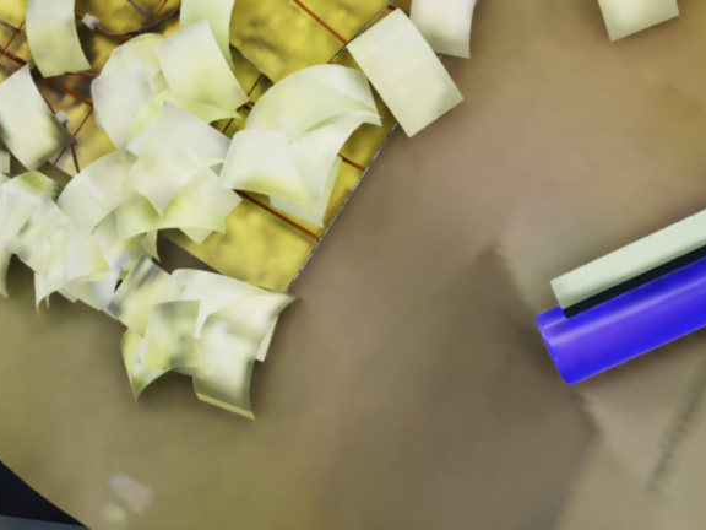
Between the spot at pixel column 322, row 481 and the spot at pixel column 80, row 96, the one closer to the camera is the spot at pixel column 322, row 481.
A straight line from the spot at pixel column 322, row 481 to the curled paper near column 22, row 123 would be one hundred fifty-one millimetres long.
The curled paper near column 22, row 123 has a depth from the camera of three hundred seventeen millimetres.
